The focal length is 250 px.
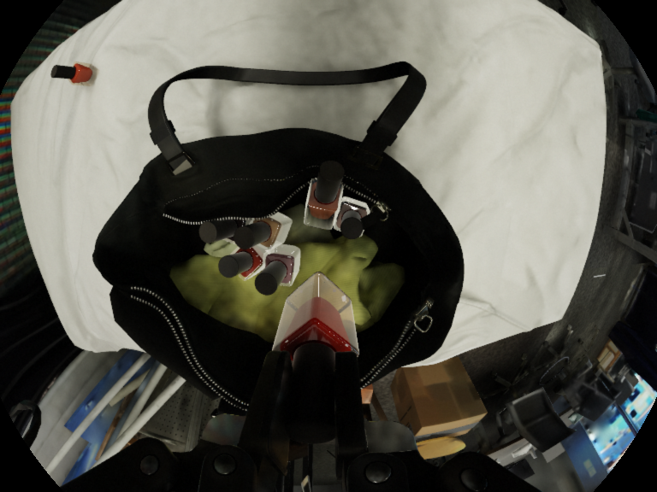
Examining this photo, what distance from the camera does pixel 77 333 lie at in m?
0.37

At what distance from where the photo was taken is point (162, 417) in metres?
0.71

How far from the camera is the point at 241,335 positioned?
0.21m

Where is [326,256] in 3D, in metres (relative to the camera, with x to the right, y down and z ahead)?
(-0.002, 0.010, 0.230)

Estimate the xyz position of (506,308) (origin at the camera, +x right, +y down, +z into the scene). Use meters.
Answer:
(0.312, 0.110, 0.351)

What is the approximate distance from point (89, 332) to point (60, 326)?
440 millimetres

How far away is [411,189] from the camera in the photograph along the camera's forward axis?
174 mm

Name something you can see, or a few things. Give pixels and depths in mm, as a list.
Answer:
- black bag [183, 330]: 148 mm
- reddish-brown nail polish [313, 207]: 189 mm
- chair [539, 430]: 871 mm

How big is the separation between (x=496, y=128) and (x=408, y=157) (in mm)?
131

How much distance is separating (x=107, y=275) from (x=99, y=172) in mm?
249

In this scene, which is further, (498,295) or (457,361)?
(457,361)

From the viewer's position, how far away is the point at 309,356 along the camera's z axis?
8.2 cm

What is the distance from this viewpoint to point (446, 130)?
24.3 centimetres

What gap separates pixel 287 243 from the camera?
0.816 feet

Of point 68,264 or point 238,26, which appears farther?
point 68,264

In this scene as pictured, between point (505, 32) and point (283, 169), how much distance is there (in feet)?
1.12

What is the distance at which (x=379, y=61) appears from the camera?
21.1cm

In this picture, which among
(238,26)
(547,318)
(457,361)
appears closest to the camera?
(238,26)
